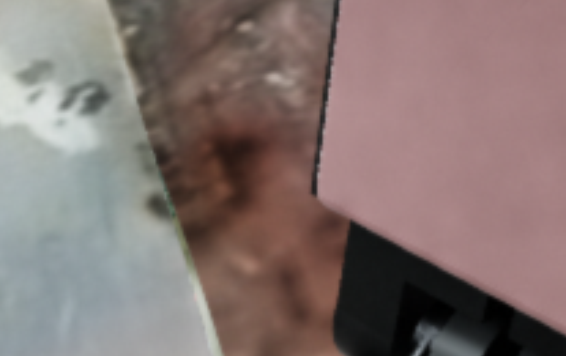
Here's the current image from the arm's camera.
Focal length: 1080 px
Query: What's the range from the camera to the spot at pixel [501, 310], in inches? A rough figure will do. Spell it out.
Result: three inches
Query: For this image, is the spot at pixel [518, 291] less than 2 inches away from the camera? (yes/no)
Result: no
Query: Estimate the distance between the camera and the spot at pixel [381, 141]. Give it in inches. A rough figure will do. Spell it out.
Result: three inches
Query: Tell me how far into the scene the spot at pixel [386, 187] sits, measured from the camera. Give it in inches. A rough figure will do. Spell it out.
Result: three inches
